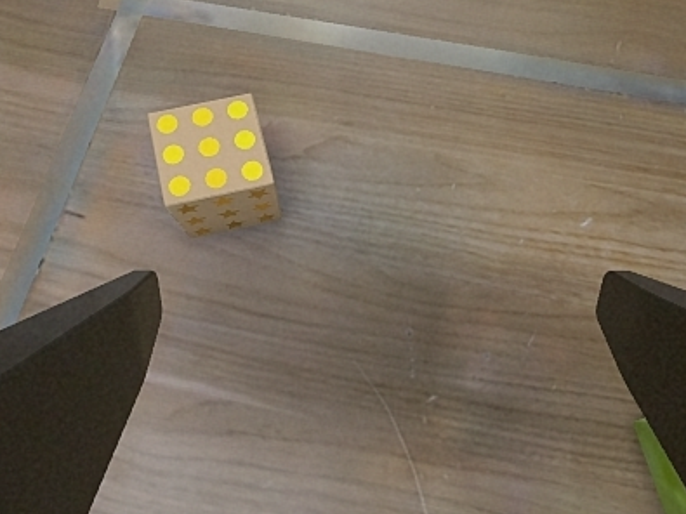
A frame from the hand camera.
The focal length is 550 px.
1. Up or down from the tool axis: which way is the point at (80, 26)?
up
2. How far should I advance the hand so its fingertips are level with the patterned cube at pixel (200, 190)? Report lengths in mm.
about 172 millimeters
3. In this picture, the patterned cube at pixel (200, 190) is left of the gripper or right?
left
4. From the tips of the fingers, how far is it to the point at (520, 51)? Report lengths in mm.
about 324 millimeters
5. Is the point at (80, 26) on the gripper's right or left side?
left
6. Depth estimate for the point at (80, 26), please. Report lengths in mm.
about 378 millimeters
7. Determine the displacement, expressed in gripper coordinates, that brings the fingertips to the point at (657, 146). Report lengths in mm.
right: 200 millimeters / down: 34 millimeters / forward: 254 millimeters
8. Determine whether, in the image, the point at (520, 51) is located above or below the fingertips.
above
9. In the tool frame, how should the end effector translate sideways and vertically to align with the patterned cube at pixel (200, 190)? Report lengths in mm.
left: 76 millimeters / down: 37 millimeters
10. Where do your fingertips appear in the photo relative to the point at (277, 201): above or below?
below
